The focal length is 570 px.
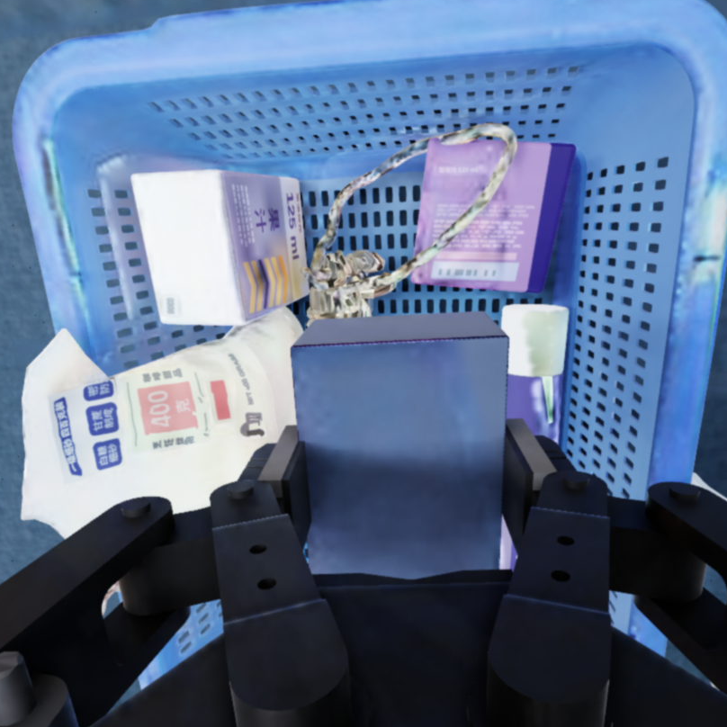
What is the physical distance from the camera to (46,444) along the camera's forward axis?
22.1cm

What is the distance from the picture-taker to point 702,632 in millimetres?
91

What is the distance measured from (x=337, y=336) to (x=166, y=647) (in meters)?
0.254

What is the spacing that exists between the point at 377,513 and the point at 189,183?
169mm

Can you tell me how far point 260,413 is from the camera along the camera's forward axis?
28.2 centimetres

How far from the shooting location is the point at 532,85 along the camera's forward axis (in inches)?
9.04

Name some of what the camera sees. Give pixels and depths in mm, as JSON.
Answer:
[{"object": "blue basket", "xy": [651, 38], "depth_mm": 192}]

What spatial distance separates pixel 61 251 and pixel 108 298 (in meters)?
0.027

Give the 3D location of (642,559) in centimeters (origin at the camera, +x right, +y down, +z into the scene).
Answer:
(5.2, 3.6, 10.0)

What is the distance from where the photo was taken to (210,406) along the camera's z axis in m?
0.269

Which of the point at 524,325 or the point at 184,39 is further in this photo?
the point at 524,325

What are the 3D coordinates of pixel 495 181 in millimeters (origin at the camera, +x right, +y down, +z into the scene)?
(58, -78, 256)

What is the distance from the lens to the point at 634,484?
23.9cm

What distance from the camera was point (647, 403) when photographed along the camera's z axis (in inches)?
8.97

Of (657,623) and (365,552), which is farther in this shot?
(365,552)

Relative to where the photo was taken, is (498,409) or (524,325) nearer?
(498,409)

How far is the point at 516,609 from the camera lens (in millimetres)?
62

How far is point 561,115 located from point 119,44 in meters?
0.178
